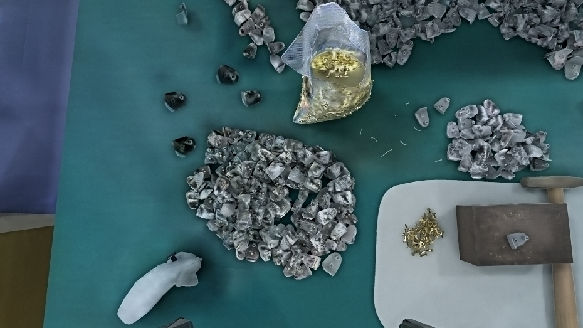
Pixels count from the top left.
**Not the length, the width: how wide is the dark brown block?
[A] 13.0 centimetres
[B] 21.2 centimetres
[C] 34.6 centimetres
[D] 8.0 centimetres**
D

**What's the distance from my viewpoint to the dark brown block?
[A] 22.5 centimetres
[B] 36.5 centimetres**
B

